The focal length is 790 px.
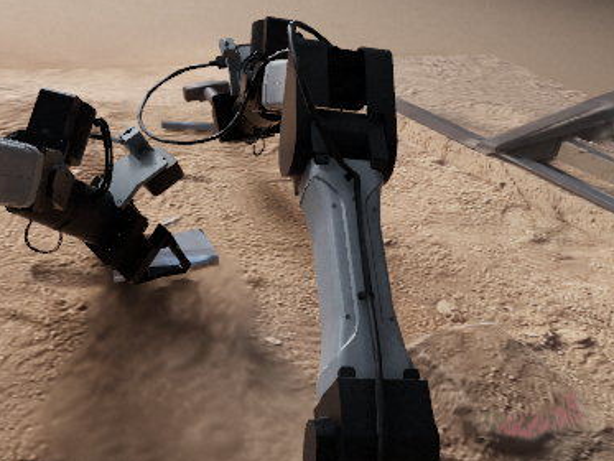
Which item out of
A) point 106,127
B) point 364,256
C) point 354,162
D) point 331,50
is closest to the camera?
point 364,256

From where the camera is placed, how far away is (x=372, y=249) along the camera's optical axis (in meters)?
0.613

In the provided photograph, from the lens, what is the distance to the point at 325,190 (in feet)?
2.084

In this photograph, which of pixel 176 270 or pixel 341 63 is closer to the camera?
pixel 341 63

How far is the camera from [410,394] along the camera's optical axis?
21.57 inches

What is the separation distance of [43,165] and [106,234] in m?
0.160

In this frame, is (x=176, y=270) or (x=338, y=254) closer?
(x=338, y=254)

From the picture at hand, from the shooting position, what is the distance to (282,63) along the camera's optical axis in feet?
2.743

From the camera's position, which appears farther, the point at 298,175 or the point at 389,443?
the point at 298,175

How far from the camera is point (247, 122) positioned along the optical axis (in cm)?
102.3

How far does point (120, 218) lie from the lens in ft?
2.748

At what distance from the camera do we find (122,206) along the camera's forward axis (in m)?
0.832

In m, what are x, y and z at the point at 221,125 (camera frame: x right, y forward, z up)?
(-0.115, 1.059, 0.140)

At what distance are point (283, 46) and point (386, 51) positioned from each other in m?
0.278

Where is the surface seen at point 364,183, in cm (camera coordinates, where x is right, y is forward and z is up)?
(4.7, 64.6, 3.8)

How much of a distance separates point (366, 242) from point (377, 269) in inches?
0.91

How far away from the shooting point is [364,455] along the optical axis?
0.520 m

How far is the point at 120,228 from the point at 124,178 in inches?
2.09

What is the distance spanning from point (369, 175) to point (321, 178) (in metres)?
0.042

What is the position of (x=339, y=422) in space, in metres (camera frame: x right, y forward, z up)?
(0.022, 0.528, -0.126)

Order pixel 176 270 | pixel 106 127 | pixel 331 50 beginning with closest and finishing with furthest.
pixel 331 50 < pixel 106 127 < pixel 176 270

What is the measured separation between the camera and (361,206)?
62.5 cm

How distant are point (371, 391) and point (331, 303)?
7.8 centimetres
